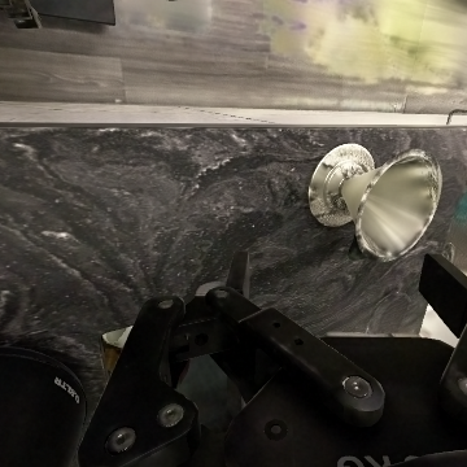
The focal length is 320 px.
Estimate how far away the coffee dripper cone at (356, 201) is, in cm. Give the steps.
Physical size ~ 12.8 cm
Edges: (308, 198), (435, 208)
Apparent size = sqrt((435 - 308)**2 + (208 - 198)**2) = 127 px
Distance from the camera = focal length * physical size / apparent size = 320 * 12.8 / 127 = 32.3 cm
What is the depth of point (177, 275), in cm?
30.4
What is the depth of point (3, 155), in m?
0.209
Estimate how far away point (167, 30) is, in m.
0.956
